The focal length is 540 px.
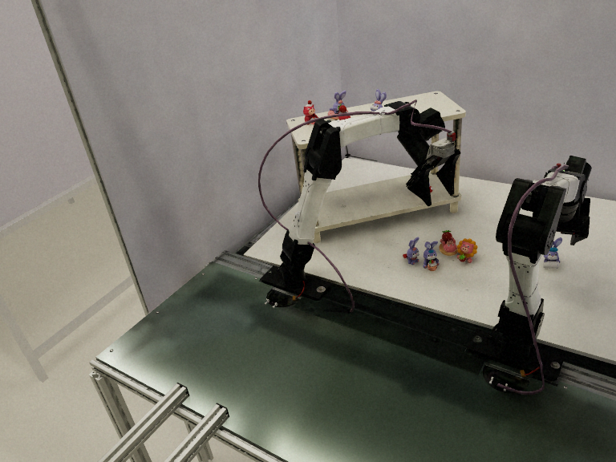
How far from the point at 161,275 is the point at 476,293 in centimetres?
86.4

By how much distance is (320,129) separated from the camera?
1.368 meters

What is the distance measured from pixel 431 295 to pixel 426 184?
0.976ft

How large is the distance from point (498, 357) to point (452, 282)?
0.287m

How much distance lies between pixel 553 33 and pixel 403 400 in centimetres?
114.0

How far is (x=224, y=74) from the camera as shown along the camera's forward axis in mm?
1518

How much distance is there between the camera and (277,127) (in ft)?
5.844

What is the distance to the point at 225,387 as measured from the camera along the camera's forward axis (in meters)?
1.247

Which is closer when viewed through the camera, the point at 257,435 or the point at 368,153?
the point at 257,435

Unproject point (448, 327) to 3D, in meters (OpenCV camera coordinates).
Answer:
(0.351, 0.241, 1.332)

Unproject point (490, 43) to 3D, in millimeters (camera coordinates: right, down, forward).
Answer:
(569, -584, 1663)

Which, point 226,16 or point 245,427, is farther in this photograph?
point 226,16

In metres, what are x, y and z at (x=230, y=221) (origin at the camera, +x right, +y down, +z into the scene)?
(-0.245, -0.029, 1.705)

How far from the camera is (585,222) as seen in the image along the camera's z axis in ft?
4.226

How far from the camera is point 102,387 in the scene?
136.6 centimetres

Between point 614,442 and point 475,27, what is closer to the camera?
point 614,442

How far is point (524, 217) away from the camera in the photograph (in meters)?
0.983

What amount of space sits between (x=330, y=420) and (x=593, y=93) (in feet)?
3.987

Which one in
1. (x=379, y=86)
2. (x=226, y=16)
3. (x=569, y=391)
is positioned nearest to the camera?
(x=569, y=391)

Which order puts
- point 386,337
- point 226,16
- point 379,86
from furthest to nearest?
point 379,86 → point 226,16 → point 386,337

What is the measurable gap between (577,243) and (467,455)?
31.30 inches

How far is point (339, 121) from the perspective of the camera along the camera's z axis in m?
1.348

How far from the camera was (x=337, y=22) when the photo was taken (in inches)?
75.55
